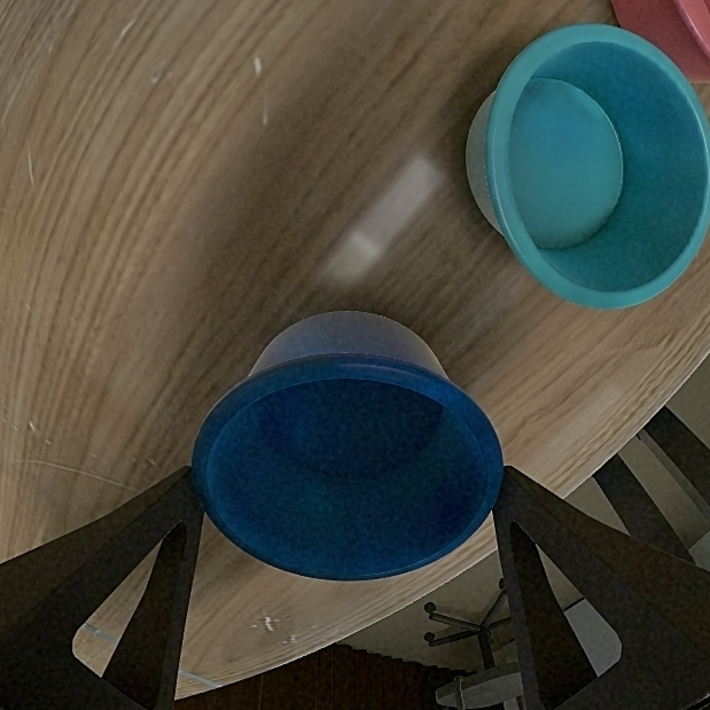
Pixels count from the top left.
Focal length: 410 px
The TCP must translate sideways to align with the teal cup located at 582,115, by 7.8 centimeters right.
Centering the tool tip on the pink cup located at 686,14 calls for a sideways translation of 9.4 centimeters right.
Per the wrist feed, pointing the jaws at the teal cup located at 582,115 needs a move up.
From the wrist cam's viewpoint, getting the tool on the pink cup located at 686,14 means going up.
